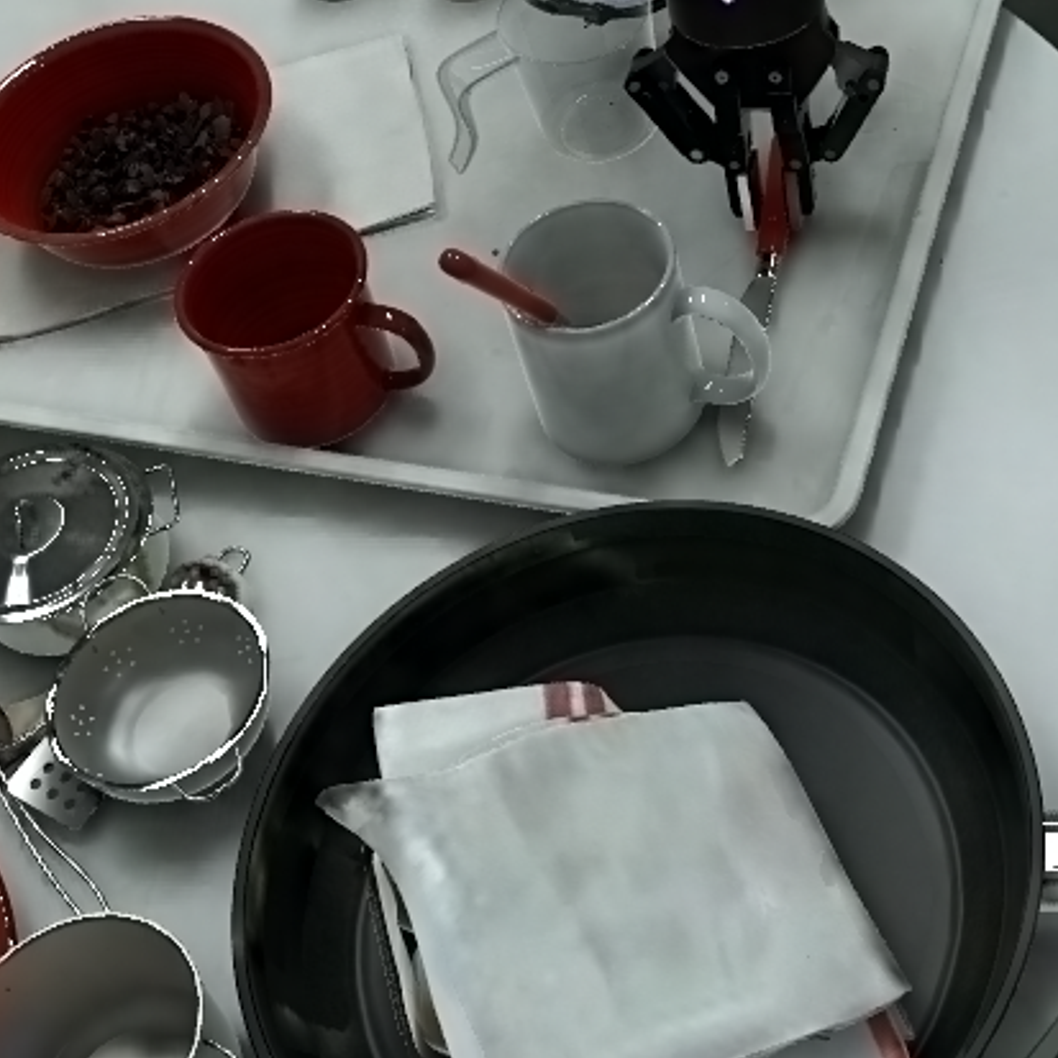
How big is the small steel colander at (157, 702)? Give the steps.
Physical span: about 9.5 cm
Edges: (125, 798), (195, 589)
Apparent span = sqrt((195 - 125)^2 + (798 - 589)^2) = 220 px
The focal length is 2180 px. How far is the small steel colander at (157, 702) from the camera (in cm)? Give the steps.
Distance = focal length * physical span / apparent span = 2180 * 9.5 / 220 = 94.1 cm
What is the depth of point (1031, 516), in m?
0.976
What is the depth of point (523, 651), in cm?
94.5
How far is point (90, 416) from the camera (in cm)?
104.4
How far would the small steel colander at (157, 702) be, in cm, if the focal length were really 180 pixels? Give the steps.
Distance = focal length * physical span / apparent span = 180 * 9.5 / 220 = 7.8 cm
